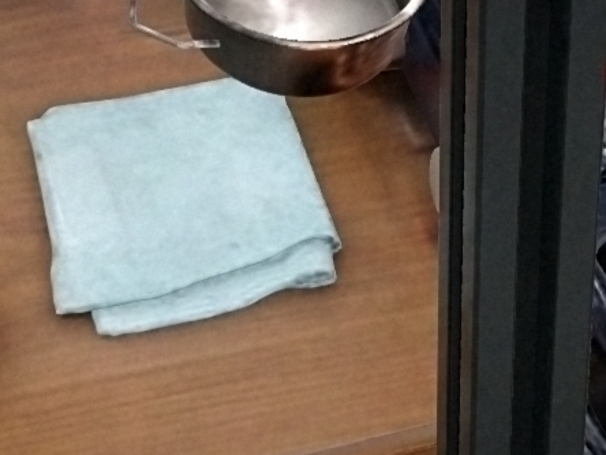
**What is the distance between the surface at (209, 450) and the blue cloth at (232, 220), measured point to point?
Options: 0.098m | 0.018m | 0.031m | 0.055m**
0.098m

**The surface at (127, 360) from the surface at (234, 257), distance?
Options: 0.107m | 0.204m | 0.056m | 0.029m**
0.056m

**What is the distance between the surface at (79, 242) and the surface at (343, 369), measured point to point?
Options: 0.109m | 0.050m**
0.109m

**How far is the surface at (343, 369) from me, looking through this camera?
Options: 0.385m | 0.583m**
0.583m

